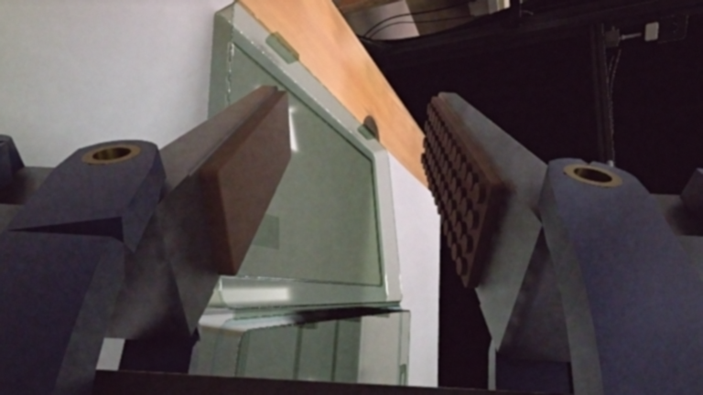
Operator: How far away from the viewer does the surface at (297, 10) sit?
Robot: 10.5 inches.
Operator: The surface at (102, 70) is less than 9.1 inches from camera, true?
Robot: Yes.
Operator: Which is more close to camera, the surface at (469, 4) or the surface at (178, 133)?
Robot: The surface at (178, 133).
